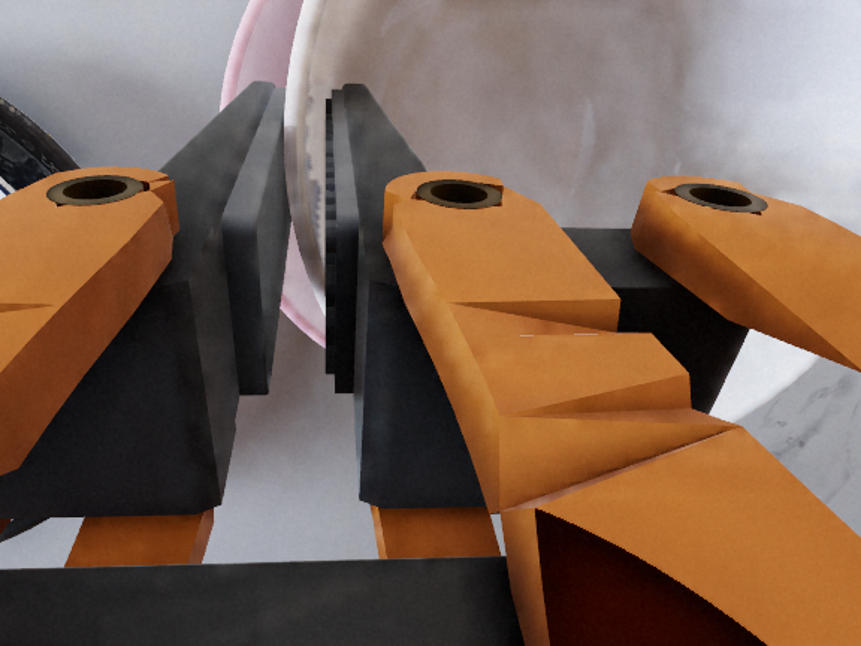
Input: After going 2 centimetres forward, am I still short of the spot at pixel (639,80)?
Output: Yes
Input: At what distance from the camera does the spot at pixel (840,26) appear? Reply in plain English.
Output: In this image, the depth of the spot at pixel (840,26) is roughly 10.4 centimetres.
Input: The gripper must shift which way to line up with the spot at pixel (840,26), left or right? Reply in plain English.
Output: For alignment with the spot at pixel (840,26), the direction of travel is right.
